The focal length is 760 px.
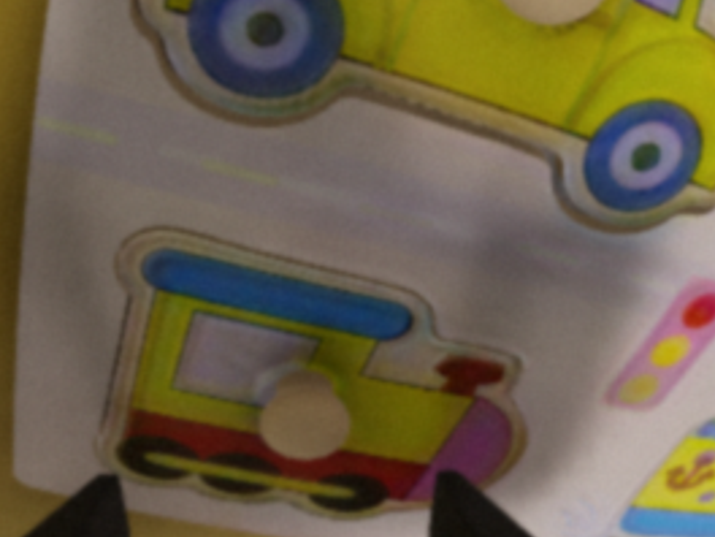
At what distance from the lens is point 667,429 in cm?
12.1

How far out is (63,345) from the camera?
0.099m

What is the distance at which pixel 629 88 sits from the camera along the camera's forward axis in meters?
0.079

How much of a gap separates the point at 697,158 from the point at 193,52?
0.060 metres

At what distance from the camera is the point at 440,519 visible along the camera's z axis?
0.340 ft

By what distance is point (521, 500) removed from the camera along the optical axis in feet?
0.430

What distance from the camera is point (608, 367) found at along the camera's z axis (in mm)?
109

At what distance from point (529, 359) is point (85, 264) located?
6.2 cm

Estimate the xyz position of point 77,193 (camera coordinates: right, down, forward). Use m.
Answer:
(-0.032, -0.008, 0.083)

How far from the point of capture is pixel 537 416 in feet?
0.378

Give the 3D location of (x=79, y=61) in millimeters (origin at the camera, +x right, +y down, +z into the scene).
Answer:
(-28, -21, 73)

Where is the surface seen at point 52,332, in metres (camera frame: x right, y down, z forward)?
(-0.041, 0.009, 0.097)

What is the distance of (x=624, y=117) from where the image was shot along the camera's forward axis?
3.21 inches

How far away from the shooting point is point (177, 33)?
7.2cm
